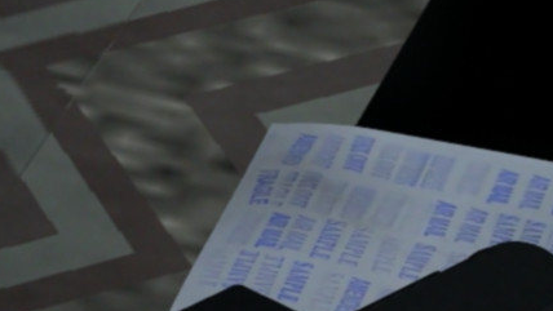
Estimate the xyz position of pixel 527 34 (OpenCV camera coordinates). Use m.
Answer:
(0.157, -0.076, 2.157)

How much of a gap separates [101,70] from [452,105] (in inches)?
33.40

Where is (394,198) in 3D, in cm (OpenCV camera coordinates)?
(6.9, 2.5, 202.7)

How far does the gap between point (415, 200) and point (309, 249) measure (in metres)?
0.08

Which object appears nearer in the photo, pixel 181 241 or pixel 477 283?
pixel 477 283

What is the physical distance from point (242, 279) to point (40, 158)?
2.837ft

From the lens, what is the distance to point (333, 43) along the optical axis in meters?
2.94

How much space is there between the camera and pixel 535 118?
2.09 m

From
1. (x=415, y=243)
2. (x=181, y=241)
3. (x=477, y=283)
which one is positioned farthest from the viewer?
(x=181, y=241)

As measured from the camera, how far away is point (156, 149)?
2826mm

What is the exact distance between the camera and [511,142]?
2.07m

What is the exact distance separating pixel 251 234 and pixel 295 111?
0.87 meters

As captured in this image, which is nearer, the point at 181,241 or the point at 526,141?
the point at 526,141

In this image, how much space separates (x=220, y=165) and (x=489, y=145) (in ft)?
2.49

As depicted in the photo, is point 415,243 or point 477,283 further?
point 415,243

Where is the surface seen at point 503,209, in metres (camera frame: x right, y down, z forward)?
(0.133, 0.032, 2.018)

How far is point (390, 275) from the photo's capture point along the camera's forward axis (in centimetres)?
197.1

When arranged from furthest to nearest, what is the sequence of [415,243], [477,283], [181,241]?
[181,241]
[415,243]
[477,283]

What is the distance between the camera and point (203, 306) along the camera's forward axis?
1438 mm

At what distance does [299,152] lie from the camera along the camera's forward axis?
2.06 metres

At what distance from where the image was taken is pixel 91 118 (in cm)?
285.7

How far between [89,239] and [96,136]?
132 mm

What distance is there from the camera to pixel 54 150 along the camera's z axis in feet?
9.26
